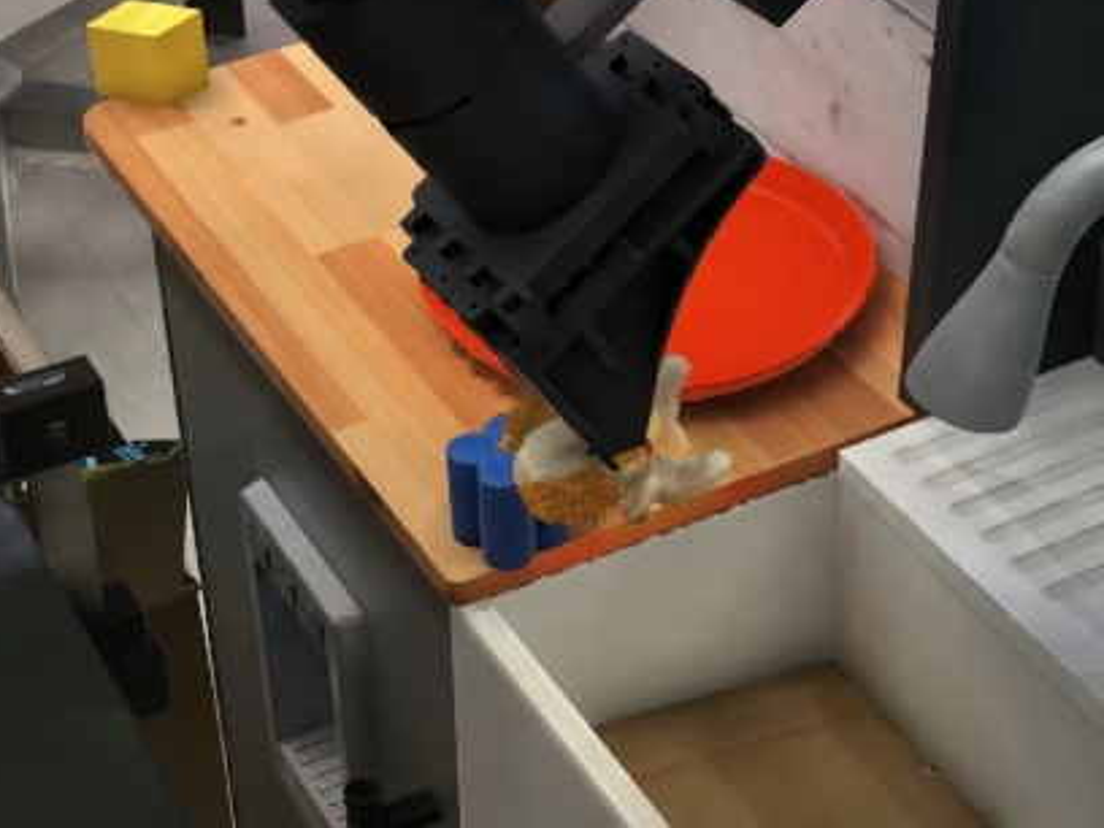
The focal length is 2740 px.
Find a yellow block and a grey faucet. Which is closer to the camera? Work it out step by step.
Yellow block: pixel (133, 58), depth: about 126.7 cm
Grey faucet: pixel (1005, 336), depth: about 81.9 cm
Depths: 81.9 < 126.7
Closer: grey faucet
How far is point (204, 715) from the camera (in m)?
1.576
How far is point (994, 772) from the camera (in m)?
1.004
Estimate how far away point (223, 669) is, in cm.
140.4
